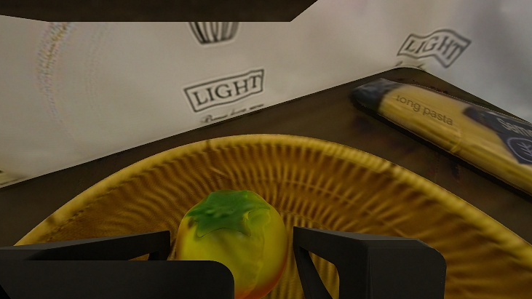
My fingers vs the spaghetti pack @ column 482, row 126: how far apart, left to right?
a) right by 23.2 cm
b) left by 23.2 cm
a
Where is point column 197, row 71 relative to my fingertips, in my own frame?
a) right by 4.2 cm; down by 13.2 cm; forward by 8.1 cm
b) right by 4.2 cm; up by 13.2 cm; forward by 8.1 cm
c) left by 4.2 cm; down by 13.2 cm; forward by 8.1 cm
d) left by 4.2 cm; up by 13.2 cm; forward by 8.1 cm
d
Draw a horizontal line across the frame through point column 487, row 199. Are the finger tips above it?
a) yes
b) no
b
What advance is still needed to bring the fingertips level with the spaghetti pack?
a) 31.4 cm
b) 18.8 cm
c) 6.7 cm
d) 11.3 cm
c
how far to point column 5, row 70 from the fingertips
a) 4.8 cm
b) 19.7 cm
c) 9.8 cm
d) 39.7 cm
b
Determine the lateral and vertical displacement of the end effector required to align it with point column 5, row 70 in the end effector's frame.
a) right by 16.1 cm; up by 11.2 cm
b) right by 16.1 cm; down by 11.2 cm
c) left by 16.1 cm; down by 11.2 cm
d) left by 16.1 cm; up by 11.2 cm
d
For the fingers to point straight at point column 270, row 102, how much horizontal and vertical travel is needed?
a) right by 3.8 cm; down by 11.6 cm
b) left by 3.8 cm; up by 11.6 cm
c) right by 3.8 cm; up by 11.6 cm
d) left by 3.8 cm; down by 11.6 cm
c
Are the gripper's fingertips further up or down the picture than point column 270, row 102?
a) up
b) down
b
